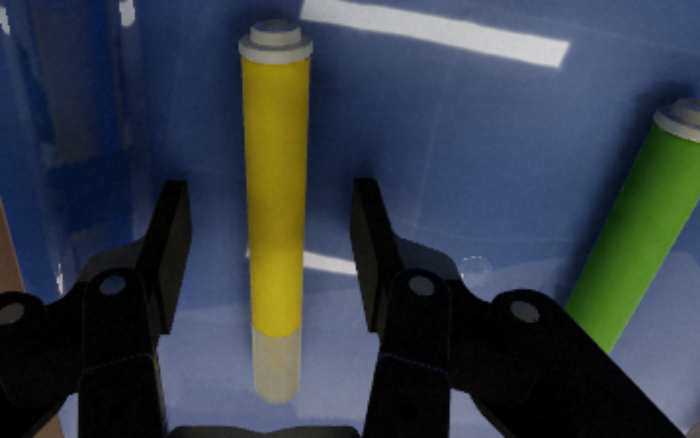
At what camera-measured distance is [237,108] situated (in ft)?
0.396

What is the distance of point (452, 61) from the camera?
12.1 cm

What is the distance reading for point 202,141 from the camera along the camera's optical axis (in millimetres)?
125

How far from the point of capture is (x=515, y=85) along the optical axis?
0.128m

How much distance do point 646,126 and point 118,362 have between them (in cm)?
14.2

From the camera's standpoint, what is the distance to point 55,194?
104 mm

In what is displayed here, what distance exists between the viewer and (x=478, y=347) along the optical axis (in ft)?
0.338

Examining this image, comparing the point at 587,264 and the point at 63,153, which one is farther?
the point at 587,264

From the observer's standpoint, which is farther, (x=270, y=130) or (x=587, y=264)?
(x=587, y=264)

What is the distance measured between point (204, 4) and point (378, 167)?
65 millimetres

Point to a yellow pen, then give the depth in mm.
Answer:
[284,231], 129 mm

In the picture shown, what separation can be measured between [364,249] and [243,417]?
11.7cm

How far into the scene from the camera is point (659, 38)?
0.125m

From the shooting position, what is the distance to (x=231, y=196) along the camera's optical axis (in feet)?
0.453

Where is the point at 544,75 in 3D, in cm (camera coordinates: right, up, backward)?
(4.8, 3.9, -12.8)

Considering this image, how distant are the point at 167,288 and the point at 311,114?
0.186ft

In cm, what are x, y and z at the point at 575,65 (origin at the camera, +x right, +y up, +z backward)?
(5.5, 4.1, -12.7)
